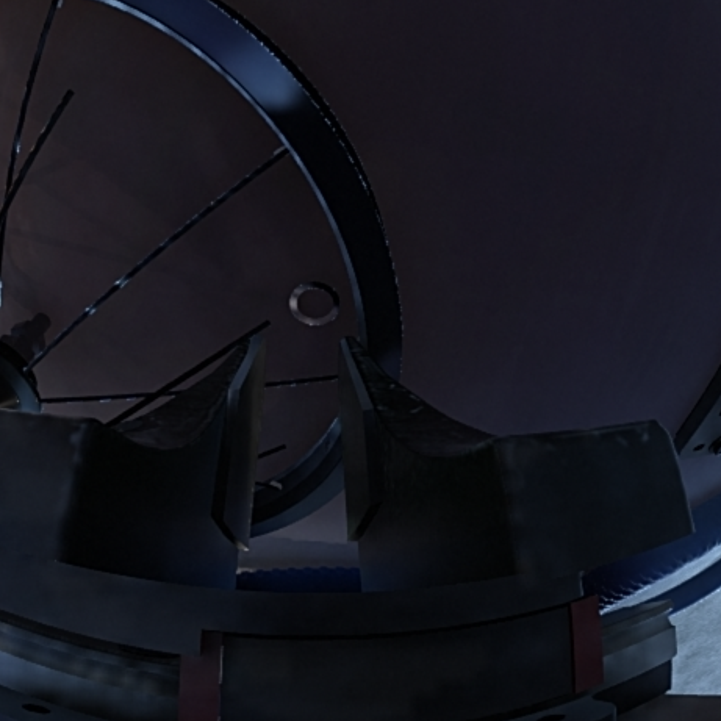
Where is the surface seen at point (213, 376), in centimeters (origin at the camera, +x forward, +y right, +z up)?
(10.1, -3.4, -0.4)

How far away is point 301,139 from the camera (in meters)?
0.093

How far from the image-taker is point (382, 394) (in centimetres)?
9.5

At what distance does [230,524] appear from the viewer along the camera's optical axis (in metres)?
0.085

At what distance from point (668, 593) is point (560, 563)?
743mm

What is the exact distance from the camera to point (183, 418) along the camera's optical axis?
77 millimetres

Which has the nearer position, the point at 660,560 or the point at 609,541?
the point at 609,541

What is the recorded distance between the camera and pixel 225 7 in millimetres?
88

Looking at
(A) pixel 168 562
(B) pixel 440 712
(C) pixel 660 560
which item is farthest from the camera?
(C) pixel 660 560

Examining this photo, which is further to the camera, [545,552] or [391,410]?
[391,410]

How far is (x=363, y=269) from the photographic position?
117mm

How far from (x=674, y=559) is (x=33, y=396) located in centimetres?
44.2

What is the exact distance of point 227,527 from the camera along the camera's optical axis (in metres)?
0.083

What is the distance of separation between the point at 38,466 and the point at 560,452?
4.1 centimetres

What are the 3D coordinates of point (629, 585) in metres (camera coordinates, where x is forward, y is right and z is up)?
(0.308, 0.239, -0.200)

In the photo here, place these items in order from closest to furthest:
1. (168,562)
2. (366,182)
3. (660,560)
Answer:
1. (168,562)
2. (366,182)
3. (660,560)

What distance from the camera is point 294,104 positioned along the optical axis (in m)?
0.088

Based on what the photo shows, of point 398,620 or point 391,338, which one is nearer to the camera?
point 398,620

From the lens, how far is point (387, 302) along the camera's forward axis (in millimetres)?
124

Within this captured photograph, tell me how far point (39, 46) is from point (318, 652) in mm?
139

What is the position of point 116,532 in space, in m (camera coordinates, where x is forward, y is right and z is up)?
(0.035, -0.022, -0.017)
